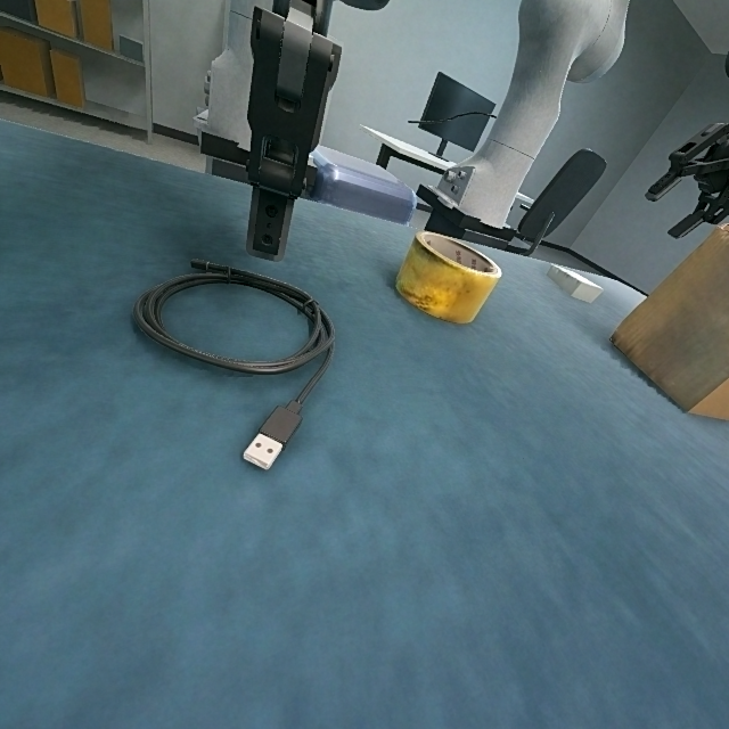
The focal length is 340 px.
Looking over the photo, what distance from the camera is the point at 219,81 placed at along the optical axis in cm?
46.3

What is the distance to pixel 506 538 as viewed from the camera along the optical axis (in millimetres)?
158

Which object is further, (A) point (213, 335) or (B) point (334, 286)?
(B) point (334, 286)

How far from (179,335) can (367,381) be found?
0.363 feet

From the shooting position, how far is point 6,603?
0.292ft

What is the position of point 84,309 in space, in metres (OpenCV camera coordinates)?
(-0.147, -0.029, 0.177)

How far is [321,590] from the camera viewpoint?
0.381 feet

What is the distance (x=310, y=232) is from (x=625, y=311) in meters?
0.620

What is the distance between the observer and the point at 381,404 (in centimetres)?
19.9

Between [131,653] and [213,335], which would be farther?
[213,335]

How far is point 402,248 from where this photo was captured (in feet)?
1.489

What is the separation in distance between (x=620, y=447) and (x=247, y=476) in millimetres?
271

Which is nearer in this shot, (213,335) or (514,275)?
(213,335)

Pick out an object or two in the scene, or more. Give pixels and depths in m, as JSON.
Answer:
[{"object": "small white box", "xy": [572, 288], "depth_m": 0.578}, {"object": "black cable", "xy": [276, 431], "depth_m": 0.150}, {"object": "yellow tape", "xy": [457, 271], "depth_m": 0.293}]

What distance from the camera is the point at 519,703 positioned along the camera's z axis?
0.111m

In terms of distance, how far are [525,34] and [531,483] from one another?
747mm

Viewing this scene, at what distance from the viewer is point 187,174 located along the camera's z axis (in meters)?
0.386

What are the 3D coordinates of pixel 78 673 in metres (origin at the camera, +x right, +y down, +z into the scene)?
(-0.072, 0.077, 0.084)
